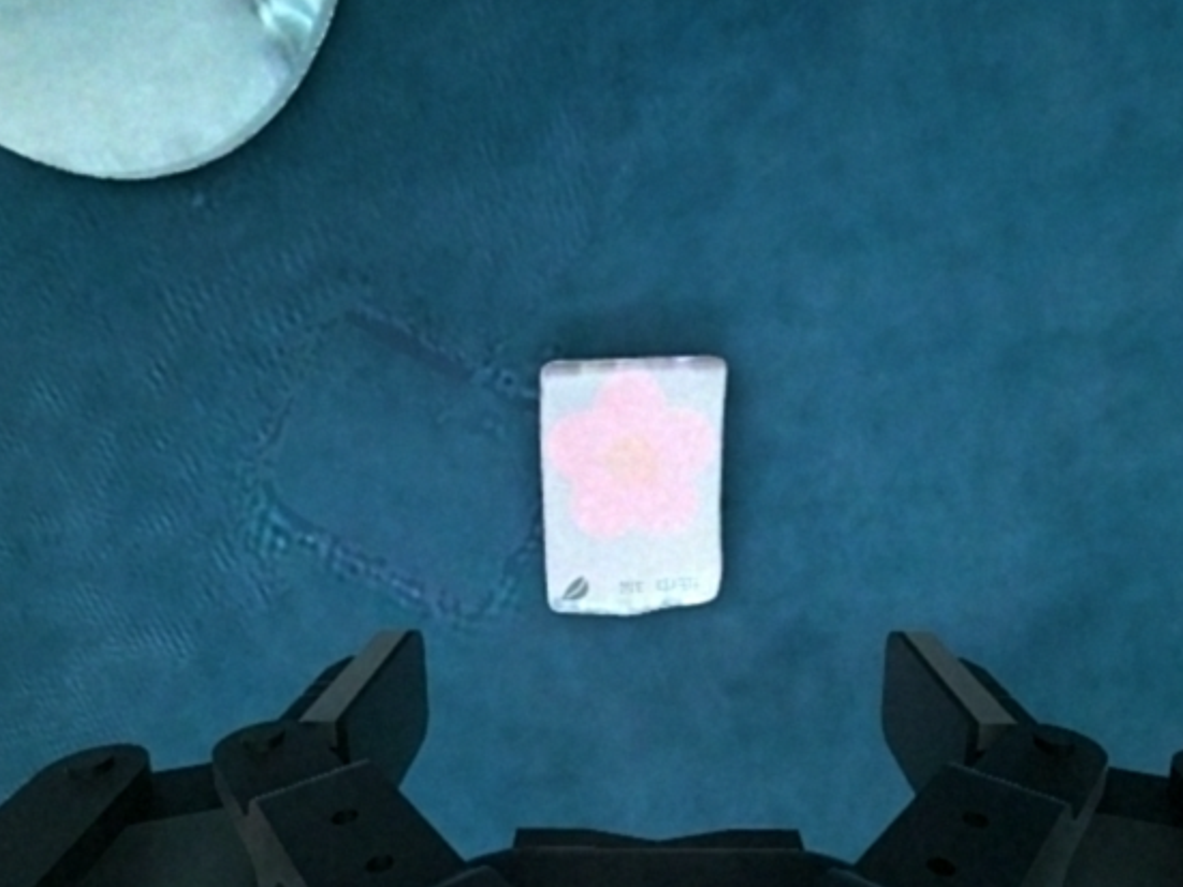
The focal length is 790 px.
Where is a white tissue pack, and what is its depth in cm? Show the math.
Pixel: (623, 514)
Edge pixels: (634, 359), (634, 613)
Apparent span = 613 - 359 = 254 px
Physical span ~ 7.9 cm
Depth = focal length * physical span / apparent span = 790 * 7.9 / 254 = 24.6 cm
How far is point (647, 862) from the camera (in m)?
0.079
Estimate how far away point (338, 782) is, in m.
0.083
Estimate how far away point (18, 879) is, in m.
0.076
